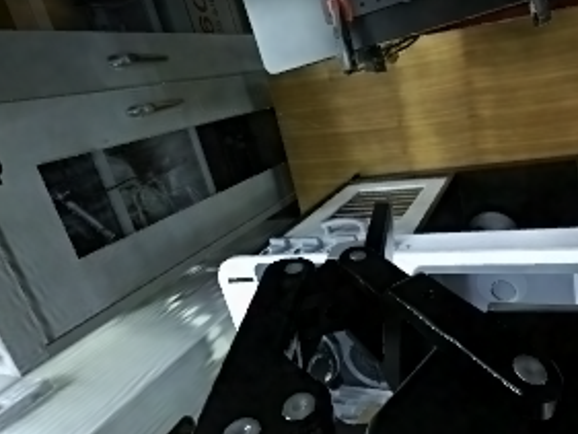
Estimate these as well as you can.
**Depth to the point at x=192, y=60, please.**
The camera is 115.2 cm from the point at x=192, y=60.

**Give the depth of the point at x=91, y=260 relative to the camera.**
Roughly 95.5 cm.

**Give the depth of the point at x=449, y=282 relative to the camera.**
It's roughly 63.2 cm from the lens.

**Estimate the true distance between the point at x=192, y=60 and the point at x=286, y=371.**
I'd say 118.2 cm.

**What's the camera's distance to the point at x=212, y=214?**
I'd estimate 119.3 cm.

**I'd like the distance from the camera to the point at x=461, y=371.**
It's roughly 7.4 cm from the lens.

